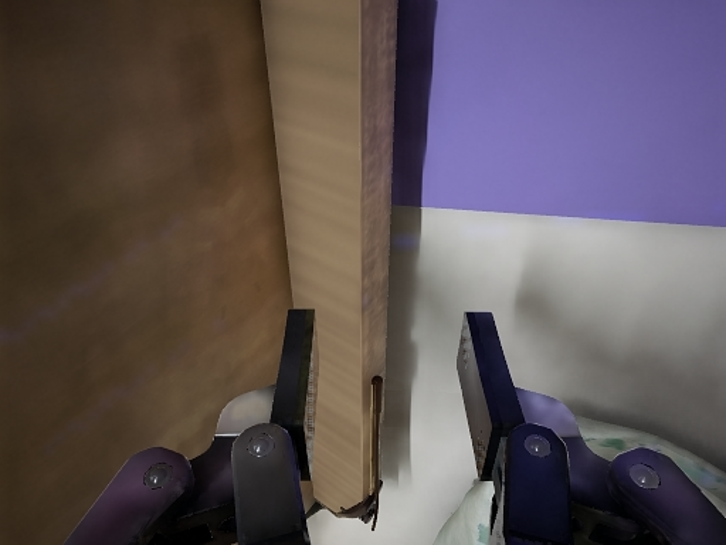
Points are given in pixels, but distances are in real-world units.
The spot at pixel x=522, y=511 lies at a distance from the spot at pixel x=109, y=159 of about 4.5 in.
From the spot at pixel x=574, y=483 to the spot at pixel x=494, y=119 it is 4.5 in.
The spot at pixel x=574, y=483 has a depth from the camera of 4.1 in.
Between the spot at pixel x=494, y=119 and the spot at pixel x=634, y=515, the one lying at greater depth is the spot at pixel x=494, y=119.
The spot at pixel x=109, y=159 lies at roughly 4.9 in from the camera.
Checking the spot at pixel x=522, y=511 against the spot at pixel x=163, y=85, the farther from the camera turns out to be the spot at pixel x=163, y=85.
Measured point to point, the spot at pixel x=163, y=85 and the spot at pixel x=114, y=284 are 2.0 in apart.
